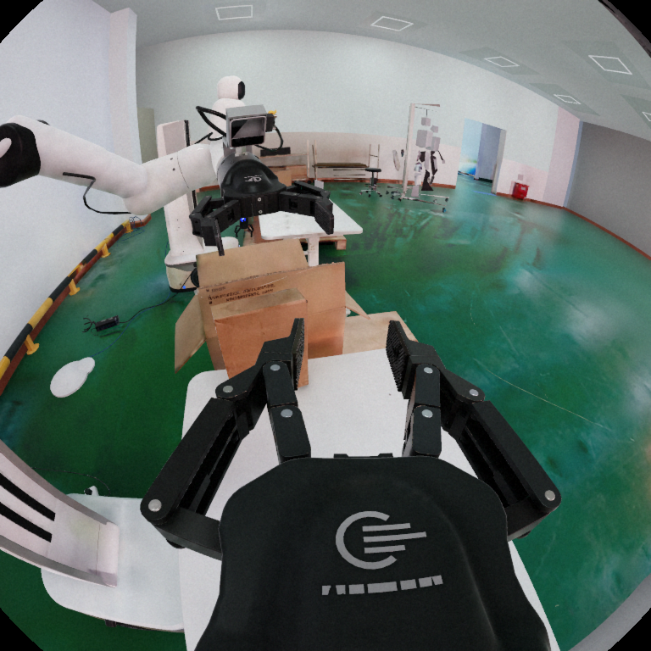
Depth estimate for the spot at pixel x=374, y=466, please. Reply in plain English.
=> Measured from the camera, the spot at pixel x=374, y=466 is 75 mm away.
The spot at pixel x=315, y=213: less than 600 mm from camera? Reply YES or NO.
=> YES
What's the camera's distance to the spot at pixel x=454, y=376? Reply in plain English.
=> From where the picture was taken, the spot at pixel x=454, y=376 is about 115 mm away.
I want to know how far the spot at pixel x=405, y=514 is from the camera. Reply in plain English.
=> Looking through the camera, the spot at pixel x=405, y=514 is about 53 mm away.
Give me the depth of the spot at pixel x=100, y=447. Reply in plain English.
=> The estimated depth of the spot at pixel x=100, y=447 from the camera is 1150 mm.
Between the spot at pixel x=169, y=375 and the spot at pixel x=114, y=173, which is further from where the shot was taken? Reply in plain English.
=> Between the spot at pixel x=169, y=375 and the spot at pixel x=114, y=173, the one that lies farther from the camera is the spot at pixel x=169, y=375.
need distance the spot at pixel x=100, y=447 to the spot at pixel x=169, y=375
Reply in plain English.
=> The direct distance between the spot at pixel x=100, y=447 and the spot at pixel x=169, y=375 works out to 619 mm.
